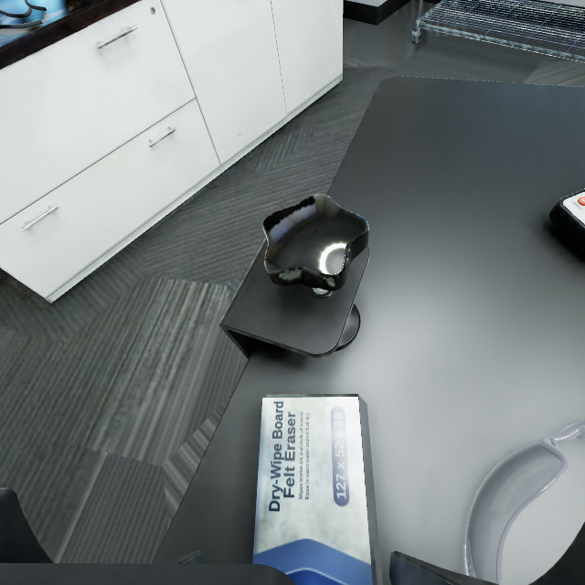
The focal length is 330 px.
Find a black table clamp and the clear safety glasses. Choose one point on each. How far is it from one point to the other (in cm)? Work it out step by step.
Black table clamp: pixel (321, 284), depth ≈ 13.8 cm
Clear safety glasses: pixel (510, 499), depth ≈ 13.4 cm
Difference across the image ≈ 11.6 cm
Depth difference = 13.8 - 13.4 = 0.4 cm
Distance = √(difference across the image² + depth difference²) = √(11.6² + 0.4²) = 11.6 cm
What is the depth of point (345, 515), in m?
0.143
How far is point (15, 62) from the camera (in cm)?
87.5
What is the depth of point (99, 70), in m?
1.016
